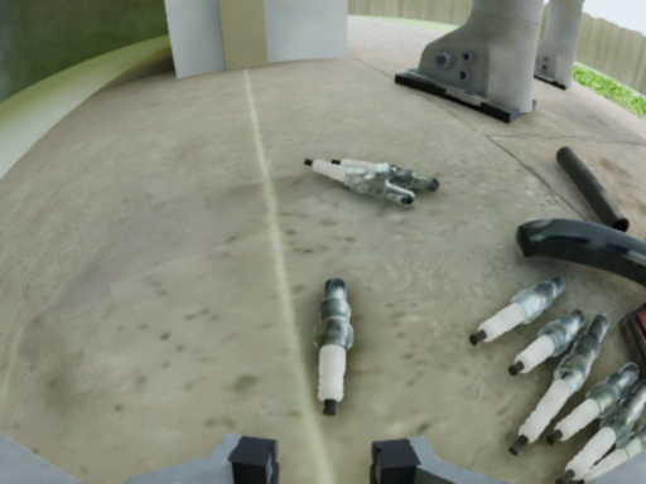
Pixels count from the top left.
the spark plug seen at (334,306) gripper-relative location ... Right: 0.003 metres; up: 0.041 metres; forward: 0.058 metres
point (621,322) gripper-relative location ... Right: 0.187 metres; up: 0.019 metres; forward: 0.055 metres
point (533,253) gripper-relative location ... Right: 0.129 metres; up: 0.066 metres; forward: 0.085 metres
